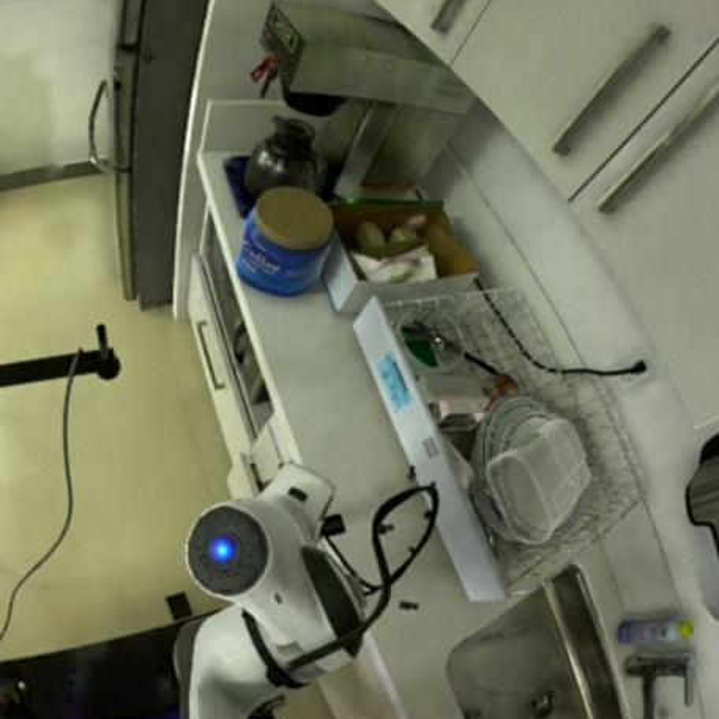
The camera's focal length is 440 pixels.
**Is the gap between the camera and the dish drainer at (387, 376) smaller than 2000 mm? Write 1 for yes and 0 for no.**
1

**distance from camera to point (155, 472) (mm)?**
1370 mm

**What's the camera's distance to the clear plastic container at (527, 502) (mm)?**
731 mm

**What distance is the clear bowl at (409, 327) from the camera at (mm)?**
906 mm

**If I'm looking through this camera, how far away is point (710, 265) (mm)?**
384 mm

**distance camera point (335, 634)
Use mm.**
298 mm

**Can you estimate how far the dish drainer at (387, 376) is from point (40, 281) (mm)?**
1594 mm

